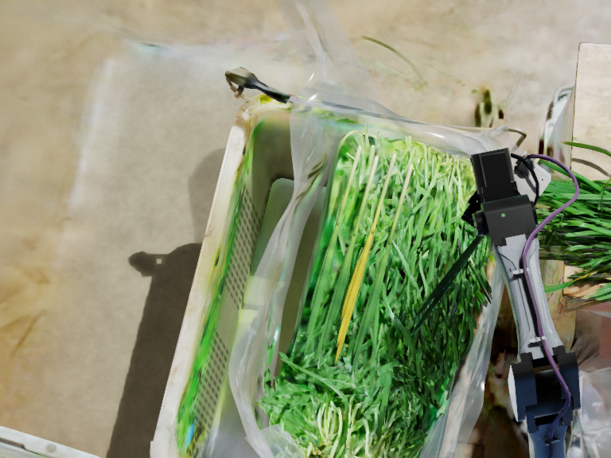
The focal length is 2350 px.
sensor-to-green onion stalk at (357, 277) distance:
3.6 meters
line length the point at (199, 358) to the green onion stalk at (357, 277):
0.4 meters
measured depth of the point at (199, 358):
3.8 meters
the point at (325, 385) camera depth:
3.6 meters
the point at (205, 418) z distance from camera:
4.0 meters
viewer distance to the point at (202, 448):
4.0 meters
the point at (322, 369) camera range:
3.6 meters
